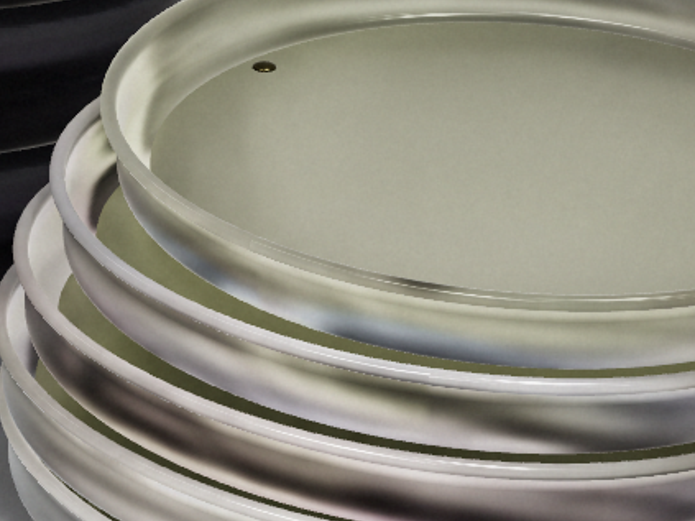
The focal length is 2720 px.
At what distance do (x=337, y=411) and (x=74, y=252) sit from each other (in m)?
0.061

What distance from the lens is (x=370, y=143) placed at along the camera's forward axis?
1.569 ft

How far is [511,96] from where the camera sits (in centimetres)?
49.9

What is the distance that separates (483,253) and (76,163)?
0.078m

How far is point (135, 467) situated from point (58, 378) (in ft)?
0.096

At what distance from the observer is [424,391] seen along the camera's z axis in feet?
1.326

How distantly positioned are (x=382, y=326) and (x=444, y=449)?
3.0 centimetres

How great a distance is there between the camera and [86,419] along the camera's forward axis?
0.454 metres

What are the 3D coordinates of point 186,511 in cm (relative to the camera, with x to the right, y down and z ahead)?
(-2.5, 3.8, 41.4)

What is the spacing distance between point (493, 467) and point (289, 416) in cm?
4.8

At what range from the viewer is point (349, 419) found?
40.9 centimetres

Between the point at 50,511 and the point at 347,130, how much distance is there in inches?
3.54

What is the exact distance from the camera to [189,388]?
0.441m

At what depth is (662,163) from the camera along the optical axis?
0.476 metres

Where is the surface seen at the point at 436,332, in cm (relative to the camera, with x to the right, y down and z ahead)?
(1.3, 1.1, 41.0)

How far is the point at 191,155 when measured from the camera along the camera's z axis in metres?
0.472

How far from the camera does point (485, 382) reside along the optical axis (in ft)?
1.313

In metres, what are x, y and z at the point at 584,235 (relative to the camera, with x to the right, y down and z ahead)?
(0.039, -0.004, 0.450)
